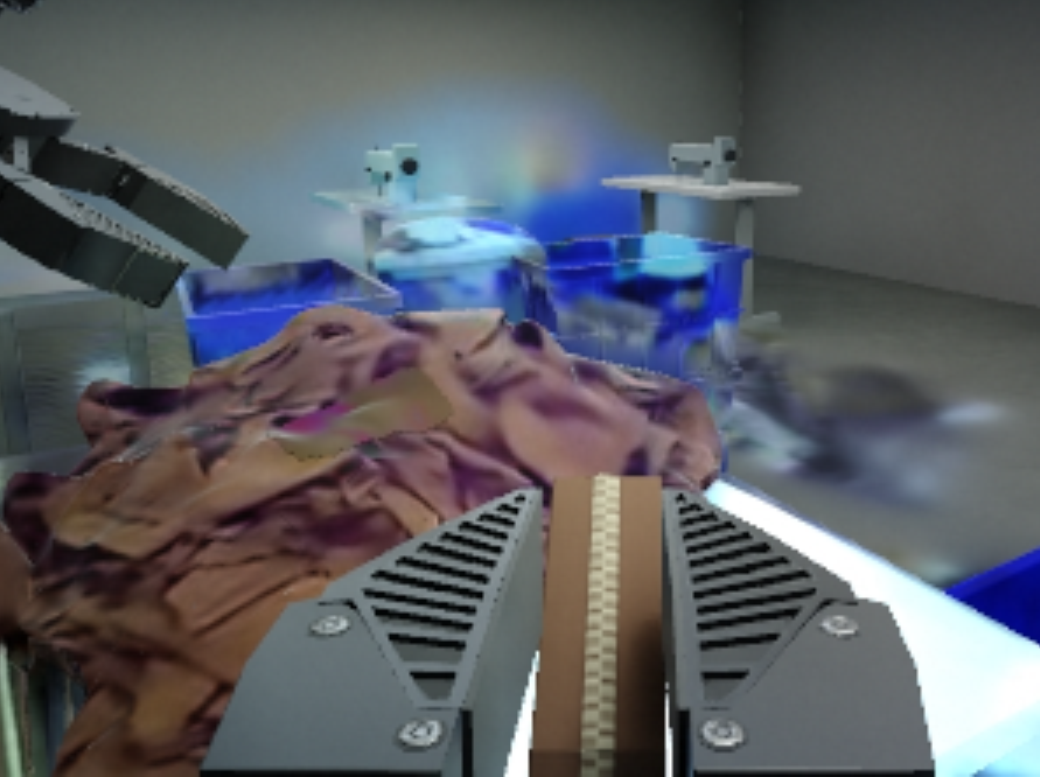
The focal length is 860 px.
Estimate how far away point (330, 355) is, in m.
0.76
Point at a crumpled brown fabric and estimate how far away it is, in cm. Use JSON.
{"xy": [155, 512], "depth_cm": 56.7}
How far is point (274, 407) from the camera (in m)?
0.71
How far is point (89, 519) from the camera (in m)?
0.60
